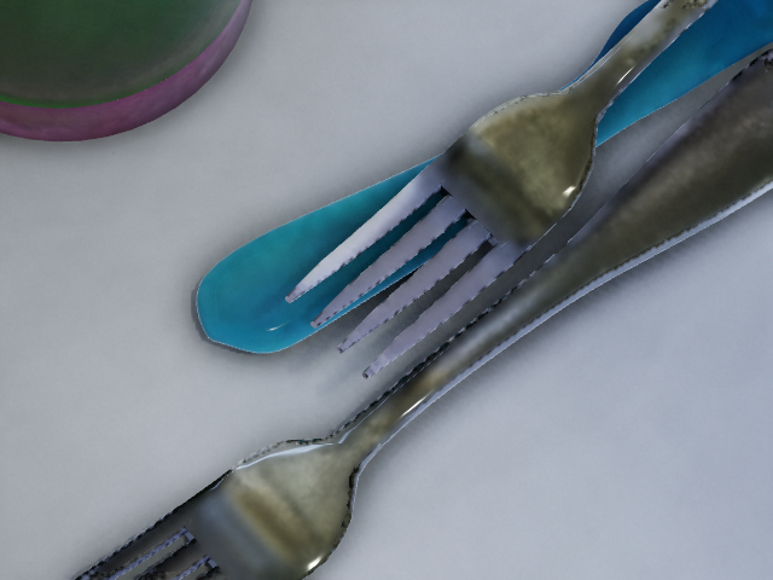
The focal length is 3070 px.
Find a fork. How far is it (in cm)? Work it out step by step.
Position in the image: (530, 169)
Endpoints: (476, 122), (562, 217)
Apparent span = sqrt((562 - 476)^2 + (217 - 122)^2) = 128 px
Actual span ≈ 2.5 cm
Depth = focal length * actual span / apparent span = 3070 * 2.5 / 128 = 60.0 cm
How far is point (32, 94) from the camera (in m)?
0.58
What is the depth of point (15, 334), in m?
0.59
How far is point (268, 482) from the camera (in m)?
0.58
